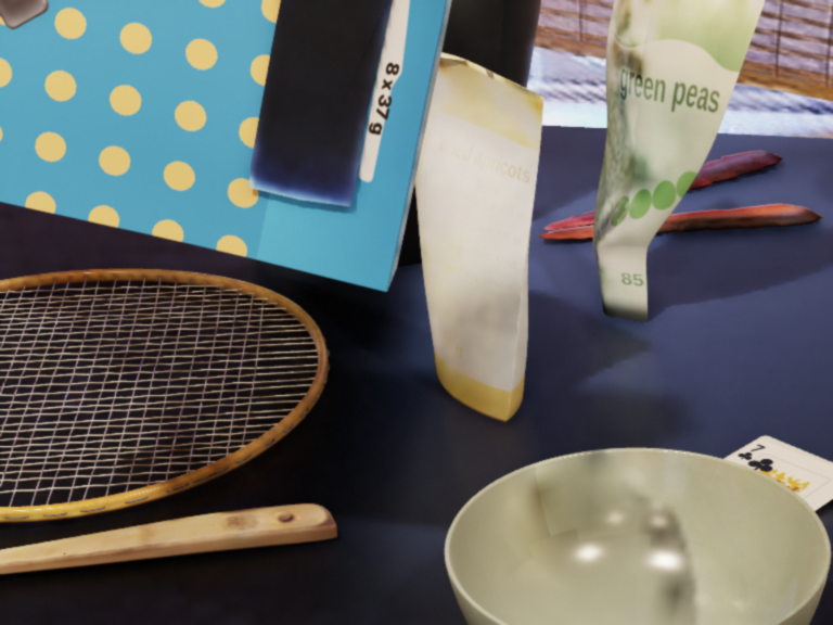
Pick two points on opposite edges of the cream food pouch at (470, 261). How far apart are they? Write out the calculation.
True span ≈ 18.8 cm
Opposite edges: (461, 403), (484, 68)
Span in the image = √((484 - 461)² + (403 - 68)²) = 336 px
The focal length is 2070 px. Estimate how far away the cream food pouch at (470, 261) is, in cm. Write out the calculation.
Depth = focal length × true span / span in the image = 2070 × 18.8 / 336 = 115.8 cm
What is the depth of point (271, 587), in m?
0.99
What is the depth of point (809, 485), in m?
1.03
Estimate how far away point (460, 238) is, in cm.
110.2
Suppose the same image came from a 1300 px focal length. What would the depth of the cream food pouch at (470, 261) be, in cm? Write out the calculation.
Depth = focal length × true span / span in the image = 1300 × 18.8 / 336 = 72.7 cm
